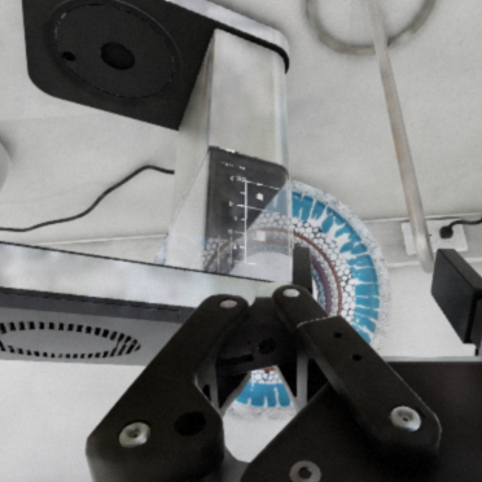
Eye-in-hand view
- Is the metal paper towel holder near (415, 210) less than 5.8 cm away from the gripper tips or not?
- no
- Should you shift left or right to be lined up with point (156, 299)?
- left
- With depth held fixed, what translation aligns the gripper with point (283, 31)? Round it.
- left 4 cm, then up 13 cm
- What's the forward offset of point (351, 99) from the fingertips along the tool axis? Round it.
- 44 cm
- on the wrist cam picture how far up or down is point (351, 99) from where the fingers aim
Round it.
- up 5 cm
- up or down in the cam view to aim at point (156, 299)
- down
